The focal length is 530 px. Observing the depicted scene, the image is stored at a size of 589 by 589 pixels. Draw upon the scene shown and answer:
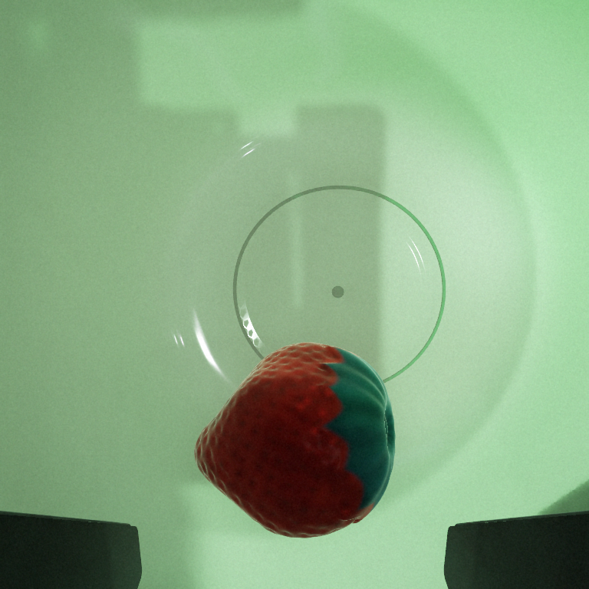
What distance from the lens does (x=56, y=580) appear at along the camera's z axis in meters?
0.068

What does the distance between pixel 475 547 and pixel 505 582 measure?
11 millimetres

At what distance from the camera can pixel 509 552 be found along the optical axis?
73 millimetres

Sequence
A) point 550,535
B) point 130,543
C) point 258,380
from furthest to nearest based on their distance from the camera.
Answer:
point 258,380 → point 130,543 → point 550,535

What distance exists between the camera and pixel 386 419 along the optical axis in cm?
13.0

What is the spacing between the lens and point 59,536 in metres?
0.069

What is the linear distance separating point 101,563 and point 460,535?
6.0 cm

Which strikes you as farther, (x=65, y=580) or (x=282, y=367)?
(x=282, y=367)

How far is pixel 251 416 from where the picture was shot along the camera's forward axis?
114mm

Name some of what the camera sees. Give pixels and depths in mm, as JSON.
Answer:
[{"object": "red toy strawberry", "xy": [323, 412], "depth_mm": 112}]

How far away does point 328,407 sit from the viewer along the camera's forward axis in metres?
0.113

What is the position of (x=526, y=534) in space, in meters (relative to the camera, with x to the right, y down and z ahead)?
(0.030, 0.031, 0.068)

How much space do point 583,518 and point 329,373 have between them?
0.069m

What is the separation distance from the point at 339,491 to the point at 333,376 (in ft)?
0.080

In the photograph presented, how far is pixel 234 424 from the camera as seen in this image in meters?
0.117

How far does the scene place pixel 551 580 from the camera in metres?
0.063

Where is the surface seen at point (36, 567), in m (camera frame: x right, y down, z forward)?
(-0.031, 0.033, 0.064)

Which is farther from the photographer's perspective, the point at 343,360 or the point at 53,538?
the point at 343,360
